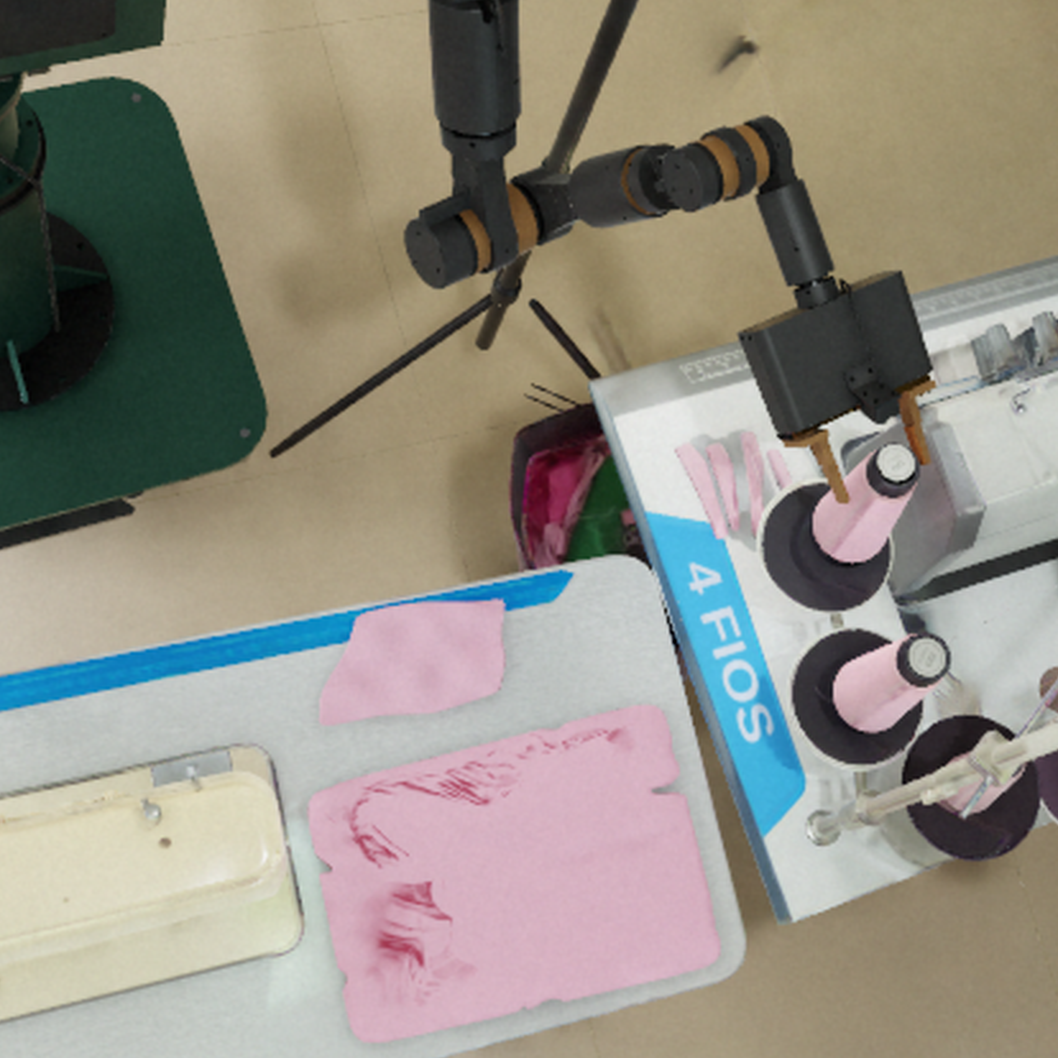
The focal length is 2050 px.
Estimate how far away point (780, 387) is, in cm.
163.0
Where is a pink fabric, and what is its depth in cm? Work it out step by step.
Location: (586, 836)
Edges: (329, 919), (694, 830)
Span in the image = √((694 - 329)² + (919 - 830)²) = 376 px
Real span ≈ 32.8 cm
Depth = focal length × real span / span in the image = 2050 × 32.8 / 376 = 178.8 cm
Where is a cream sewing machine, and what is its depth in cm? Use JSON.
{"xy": [85, 921], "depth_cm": 149.8}
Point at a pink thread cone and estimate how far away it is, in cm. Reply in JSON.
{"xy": [849, 548], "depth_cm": 176.2}
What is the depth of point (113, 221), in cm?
237.7
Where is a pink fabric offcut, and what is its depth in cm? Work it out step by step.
Location: (466, 645)
Edges: (335, 668), (503, 647)
Span in the image = √((503 - 335)² + (668 - 647)²) = 169 px
Real span ≈ 14.9 cm
Depth = focal length × real span / span in the image = 2050 × 14.9 / 169 = 180.7 cm
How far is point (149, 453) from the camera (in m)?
2.311
